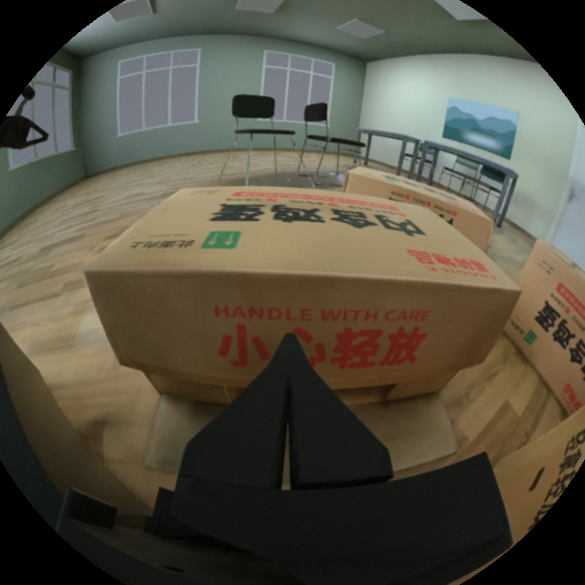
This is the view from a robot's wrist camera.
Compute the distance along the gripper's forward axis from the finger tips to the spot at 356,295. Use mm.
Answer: 106 millimetres
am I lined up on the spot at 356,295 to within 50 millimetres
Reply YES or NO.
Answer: NO
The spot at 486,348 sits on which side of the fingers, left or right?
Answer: Right
